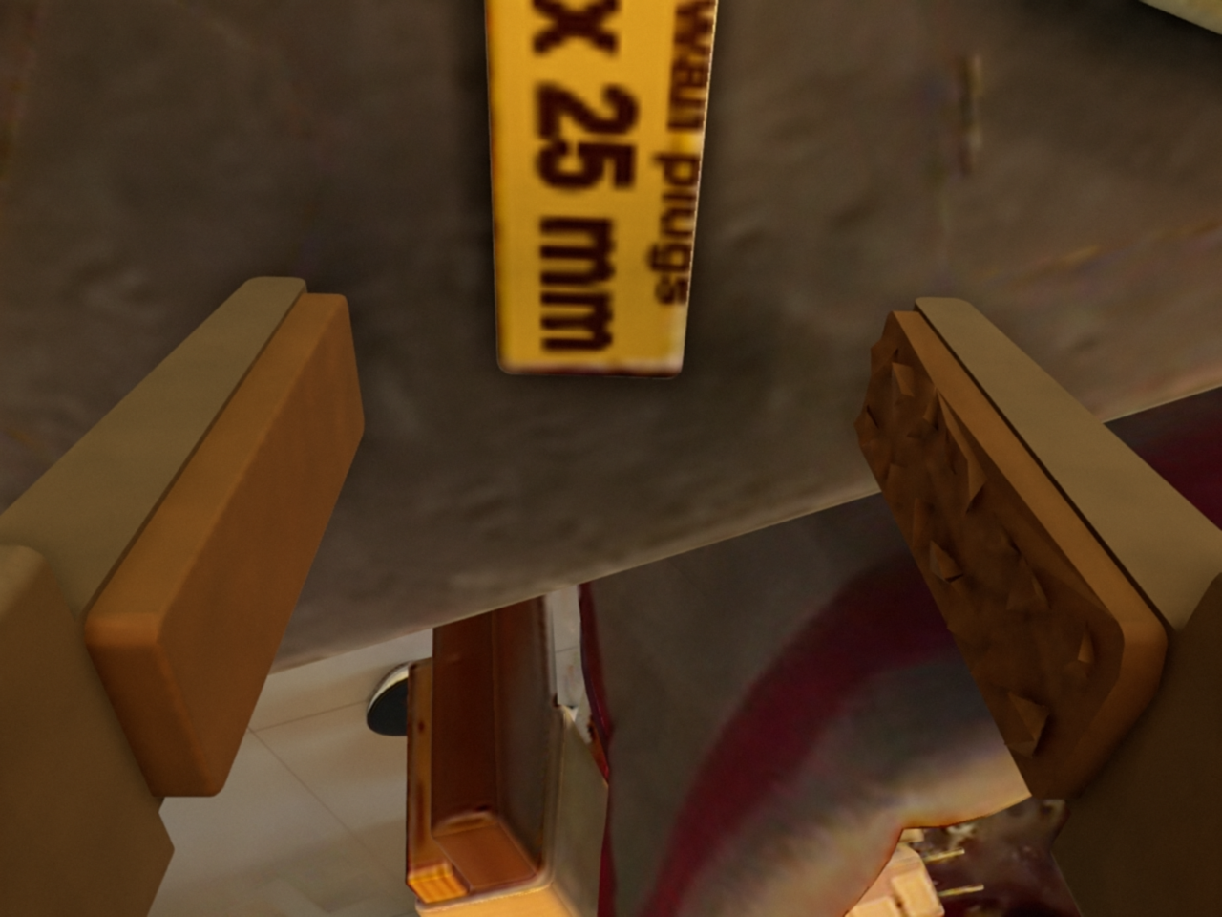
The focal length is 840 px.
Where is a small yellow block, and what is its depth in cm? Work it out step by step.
Location: (609, 151)
Edge pixels: (491, 189), (698, 189)
Apparent size = 698 - 491 = 207 px
Physical size ≈ 1.7 cm
Depth = focal length · physical size / apparent size = 840 · 1.7 / 207 = 6.9 cm
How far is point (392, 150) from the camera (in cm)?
7.4
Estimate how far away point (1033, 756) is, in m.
0.044
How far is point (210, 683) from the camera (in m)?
0.040
